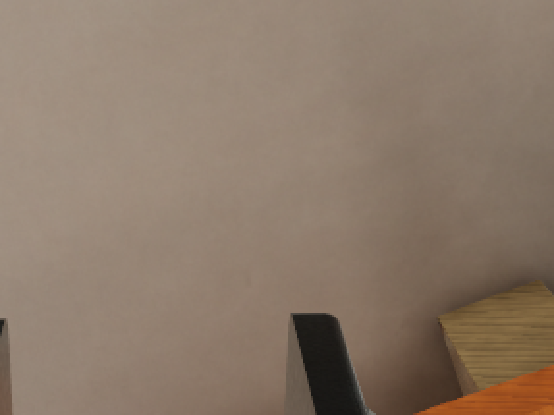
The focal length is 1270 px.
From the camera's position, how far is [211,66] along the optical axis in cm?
43.6

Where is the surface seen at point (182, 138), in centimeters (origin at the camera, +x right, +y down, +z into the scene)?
(-3.3, -2.4, 44.3)

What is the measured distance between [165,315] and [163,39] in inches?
4.06

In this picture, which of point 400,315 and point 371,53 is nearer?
point 371,53

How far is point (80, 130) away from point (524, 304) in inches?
6.72

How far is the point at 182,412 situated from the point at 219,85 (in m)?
0.13

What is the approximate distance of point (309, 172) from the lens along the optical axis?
17.86 inches

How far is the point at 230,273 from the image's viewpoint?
463 mm

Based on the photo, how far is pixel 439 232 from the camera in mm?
468

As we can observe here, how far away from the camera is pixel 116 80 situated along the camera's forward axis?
433 mm

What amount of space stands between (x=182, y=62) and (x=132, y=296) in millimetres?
89

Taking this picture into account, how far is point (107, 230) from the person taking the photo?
452mm

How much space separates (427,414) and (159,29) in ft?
0.51

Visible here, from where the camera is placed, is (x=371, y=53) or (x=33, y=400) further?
(x=33, y=400)

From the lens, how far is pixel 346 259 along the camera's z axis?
46.7 centimetres

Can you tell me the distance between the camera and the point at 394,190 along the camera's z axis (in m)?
0.46

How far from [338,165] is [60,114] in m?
0.10

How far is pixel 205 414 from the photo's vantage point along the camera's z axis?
1.583 ft

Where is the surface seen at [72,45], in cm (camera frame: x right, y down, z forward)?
(-6.9, -5.5, 42.7)

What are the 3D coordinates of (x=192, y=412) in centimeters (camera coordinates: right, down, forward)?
(-3.2, 7.8, 48.2)
